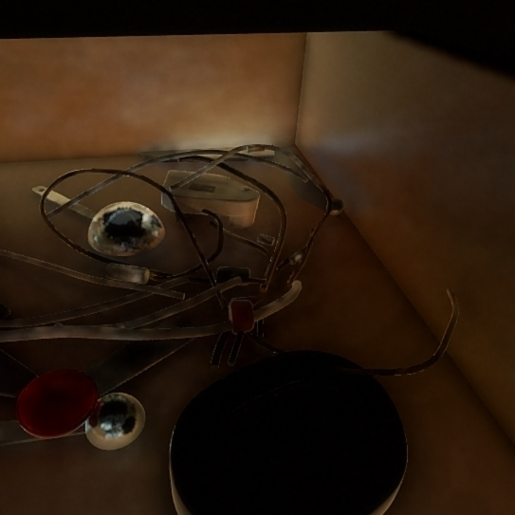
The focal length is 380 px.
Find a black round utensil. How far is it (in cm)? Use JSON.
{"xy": [238, 493], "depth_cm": 9.3}
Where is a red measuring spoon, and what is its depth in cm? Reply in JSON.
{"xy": [64, 397], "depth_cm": 12.7}
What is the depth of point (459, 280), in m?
0.136
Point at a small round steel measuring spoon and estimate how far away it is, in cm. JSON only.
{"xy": [128, 422], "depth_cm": 11.8}
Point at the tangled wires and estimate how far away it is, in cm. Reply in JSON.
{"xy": [128, 271], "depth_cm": 15.6}
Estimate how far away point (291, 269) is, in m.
0.186
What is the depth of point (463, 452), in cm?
11.8
